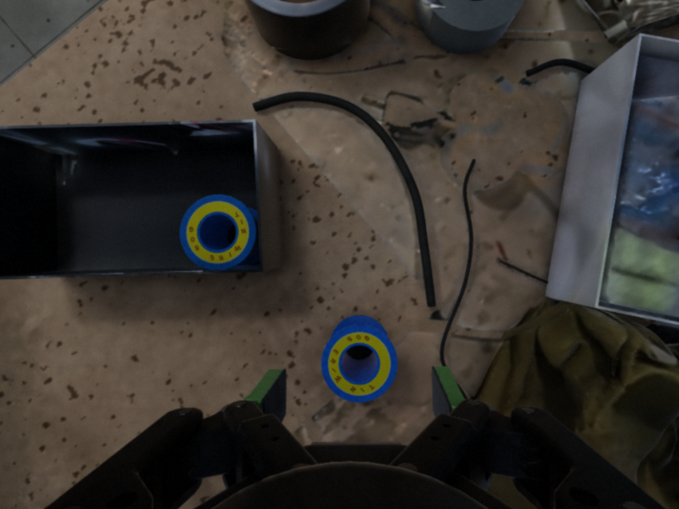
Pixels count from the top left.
The real-world distance between the black tray located at <116, 175> and the blue solder spool located at <364, 388> is approximately 25 cm.
The width of the blue solder spool located at <364, 388> is 5 cm.
Between the blue solder spool located at <364, 388> and the black tray located at <116, 175>, the object deeper in the scene is the black tray.
